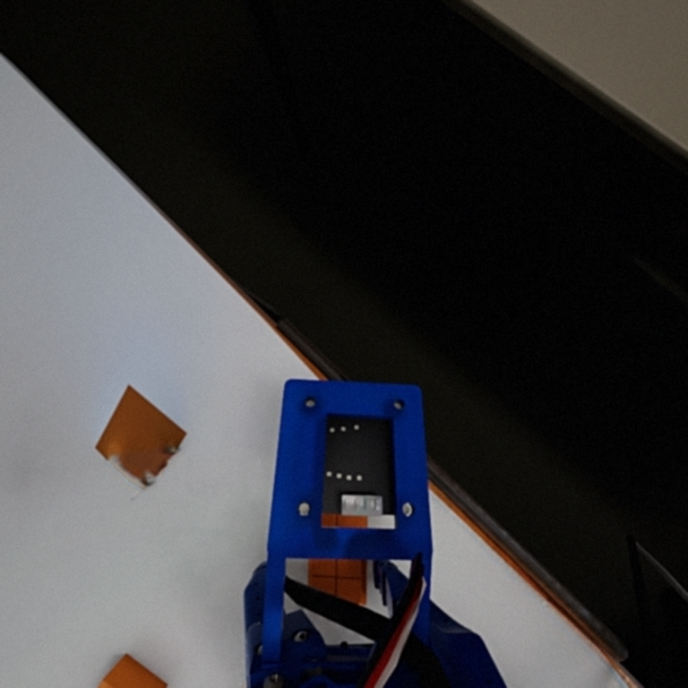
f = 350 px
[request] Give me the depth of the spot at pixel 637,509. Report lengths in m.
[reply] 0.853
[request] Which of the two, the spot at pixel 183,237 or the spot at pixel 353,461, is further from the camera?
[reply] spot at pixel 183,237
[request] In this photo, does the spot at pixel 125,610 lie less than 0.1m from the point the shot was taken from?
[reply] No
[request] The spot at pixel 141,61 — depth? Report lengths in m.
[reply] 1.098
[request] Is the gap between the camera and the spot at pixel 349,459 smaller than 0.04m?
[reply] No
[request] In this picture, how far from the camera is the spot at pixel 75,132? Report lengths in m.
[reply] 0.250
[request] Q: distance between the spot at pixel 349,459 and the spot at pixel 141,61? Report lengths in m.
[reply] 1.504
